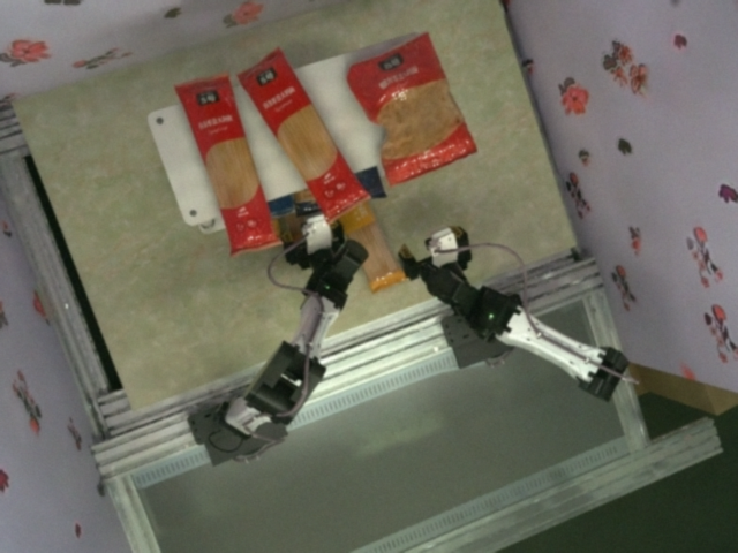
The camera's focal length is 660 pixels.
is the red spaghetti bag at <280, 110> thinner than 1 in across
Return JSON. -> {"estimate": false}
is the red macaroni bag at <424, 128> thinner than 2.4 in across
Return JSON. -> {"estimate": false}
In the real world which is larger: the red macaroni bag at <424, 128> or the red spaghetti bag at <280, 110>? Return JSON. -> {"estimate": "red spaghetti bag"}
